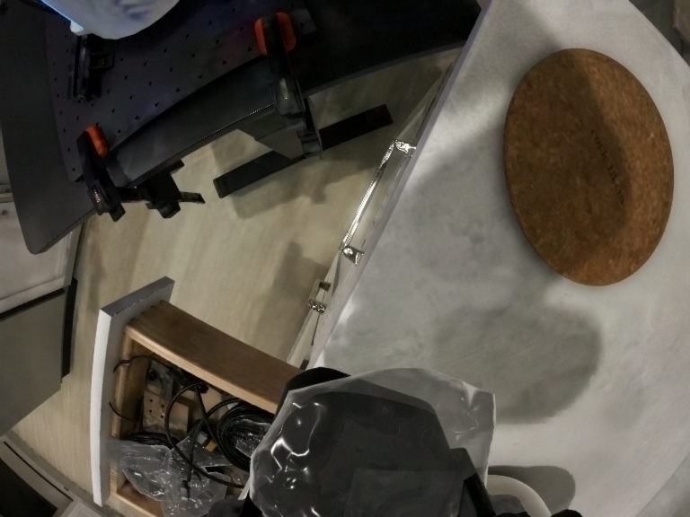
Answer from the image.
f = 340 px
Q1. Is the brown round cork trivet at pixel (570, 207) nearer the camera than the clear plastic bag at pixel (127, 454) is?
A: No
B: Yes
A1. B: Yes

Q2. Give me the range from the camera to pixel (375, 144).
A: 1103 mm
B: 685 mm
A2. A: 1103 mm

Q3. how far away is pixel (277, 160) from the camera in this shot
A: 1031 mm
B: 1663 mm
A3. A: 1031 mm

